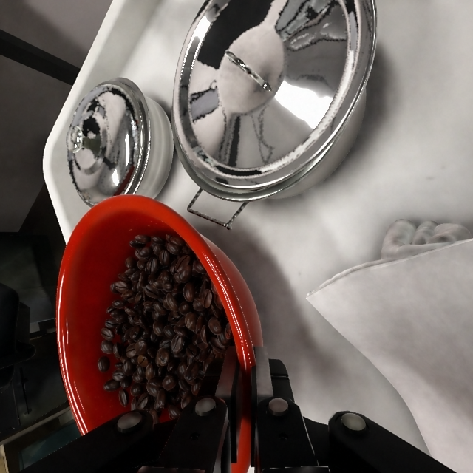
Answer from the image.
| lateral and vertical TCP move to the steel lidded pot at (295, 186) | 0.023 meters to the right, then 0.082 meters up |
| fingertips to the steel lid at (228, 105) | 0.008 meters to the left, then 0.118 meters up, then 0.006 meters forward |
| remaining stroke from the jaw tips to the steel lidded pot at (295, 186) | 0.009 meters |
| Image vertical correction to aim the gripper at the knobbed steel lid at (115, 128) | Up |
